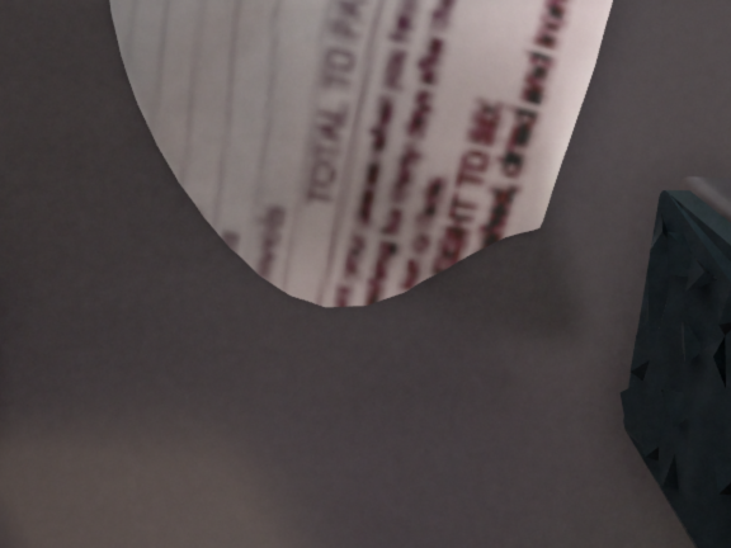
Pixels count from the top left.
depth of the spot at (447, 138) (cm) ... 9
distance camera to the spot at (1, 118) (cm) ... 8
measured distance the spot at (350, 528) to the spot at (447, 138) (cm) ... 4
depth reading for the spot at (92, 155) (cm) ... 9
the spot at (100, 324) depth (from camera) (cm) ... 8
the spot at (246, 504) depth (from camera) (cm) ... 9
